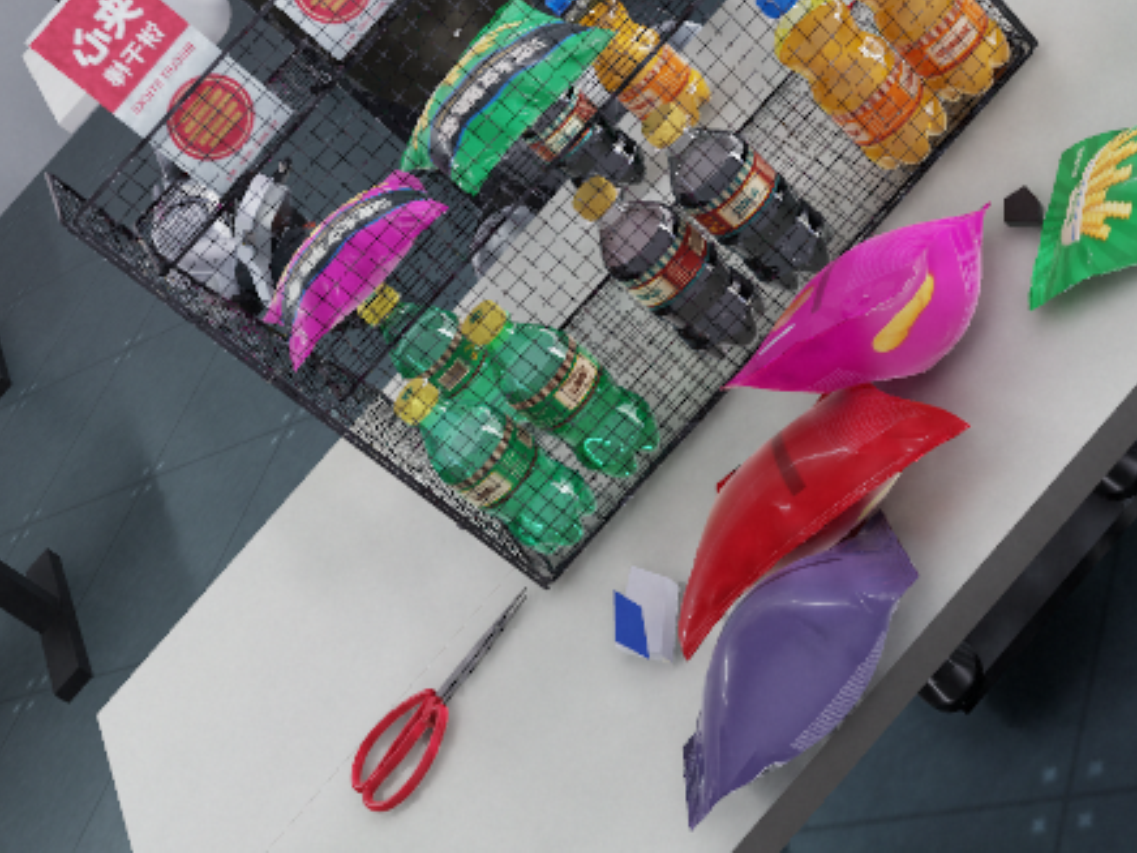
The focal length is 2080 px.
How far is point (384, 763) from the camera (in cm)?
139.5
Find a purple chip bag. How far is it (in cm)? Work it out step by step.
Location: (825, 624)
Opposite edges: (738, 602), (828, 730)
Apparent size = √((828 − 738)² + (730 − 602)²) = 156 px
Physical size ≈ 8.3 cm
Depth = focal length × physical size ÷ apparent size = 2080 × 8.3 ÷ 156 = 110.7 cm
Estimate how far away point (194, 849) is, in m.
1.52
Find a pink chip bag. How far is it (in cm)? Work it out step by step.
Location: (914, 272)
Opposite edges: (844, 253), (881, 380)
Apparent size = √((881 − 844)² + (380 − 253)²) = 132 px
Physical size ≈ 7.9 cm
Depth = focal length × physical size ÷ apparent size = 2080 × 7.9 ÷ 132 = 124.5 cm
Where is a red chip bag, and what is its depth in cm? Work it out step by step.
Location: (830, 449)
Opposite edges: (683, 593), (909, 399)
Apparent size = √((909 − 683)² + (593 − 399)²) = 298 px
Physical size ≈ 16.9 cm
Depth = focal length × physical size ÷ apparent size = 2080 × 16.9 ÷ 298 = 118.0 cm
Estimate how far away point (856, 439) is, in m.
1.17
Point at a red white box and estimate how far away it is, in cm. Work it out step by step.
Location: (89, 45)
Opposite edges: (86, 90), (161, 1)
Apparent size = √((161 − 86)² + (90 − 1)²) = 116 px
Physical size ≈ 6.7 cm
Depth = focal length × physical size ÷ apparent size = 2080 × 6.7 ÷ 116 = 120.1 cm
